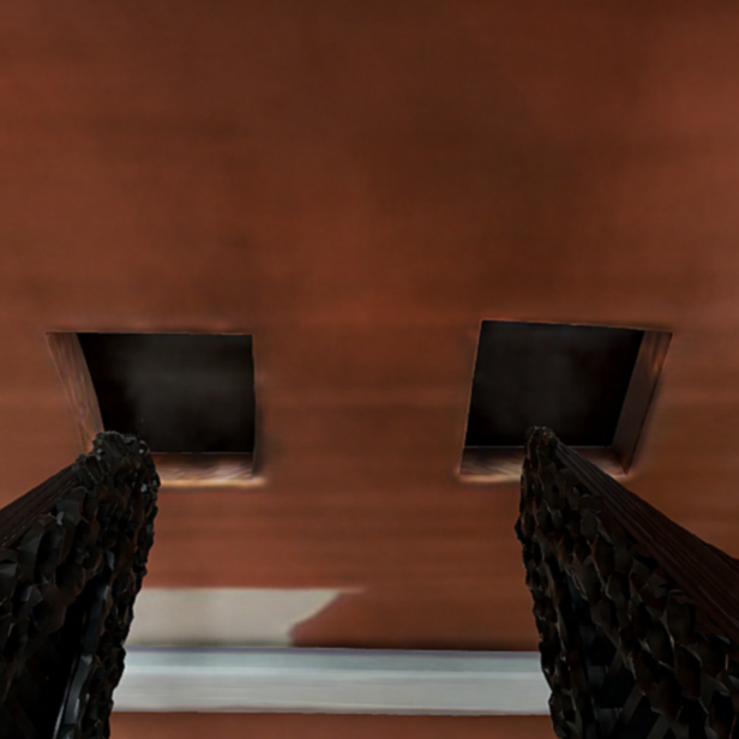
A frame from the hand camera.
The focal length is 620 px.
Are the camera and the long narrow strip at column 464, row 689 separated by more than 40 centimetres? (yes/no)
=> No
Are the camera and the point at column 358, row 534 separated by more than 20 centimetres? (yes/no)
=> No
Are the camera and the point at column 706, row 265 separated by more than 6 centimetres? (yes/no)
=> Yes
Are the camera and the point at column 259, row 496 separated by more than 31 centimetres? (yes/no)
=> No
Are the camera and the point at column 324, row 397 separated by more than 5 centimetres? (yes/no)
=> Yes
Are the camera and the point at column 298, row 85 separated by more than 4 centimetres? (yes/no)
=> Yes
